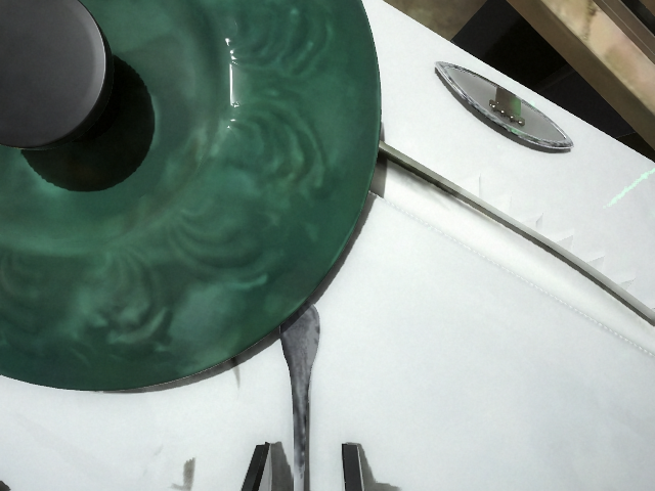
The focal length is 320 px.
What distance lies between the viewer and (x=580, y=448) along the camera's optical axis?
150mm

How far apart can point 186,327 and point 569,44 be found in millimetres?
389

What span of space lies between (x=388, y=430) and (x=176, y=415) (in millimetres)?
100

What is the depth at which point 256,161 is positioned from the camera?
0.119 m

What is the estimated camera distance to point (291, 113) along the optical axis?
0.121m

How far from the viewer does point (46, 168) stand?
0.122 m

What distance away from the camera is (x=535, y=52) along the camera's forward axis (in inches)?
29.39

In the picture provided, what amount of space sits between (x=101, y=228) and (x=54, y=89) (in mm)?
48

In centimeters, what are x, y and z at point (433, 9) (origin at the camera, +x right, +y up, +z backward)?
(33.5, 74.7, -100.8)

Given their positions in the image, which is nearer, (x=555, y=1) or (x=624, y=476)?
(x=624, y=476)

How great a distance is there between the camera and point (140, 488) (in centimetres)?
15.2

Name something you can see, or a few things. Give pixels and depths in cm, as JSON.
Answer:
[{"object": "fork", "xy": [304, 319], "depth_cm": 14.4}]

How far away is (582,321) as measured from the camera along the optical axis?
0.153 metres

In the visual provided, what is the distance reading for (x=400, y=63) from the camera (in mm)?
187

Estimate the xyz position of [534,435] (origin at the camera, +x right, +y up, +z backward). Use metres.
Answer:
(0.098, -0.089, -0.150)

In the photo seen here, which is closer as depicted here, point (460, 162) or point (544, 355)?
point (544, 355)

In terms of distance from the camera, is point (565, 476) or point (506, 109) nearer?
point (565, 476)

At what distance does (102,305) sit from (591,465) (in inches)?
8.97
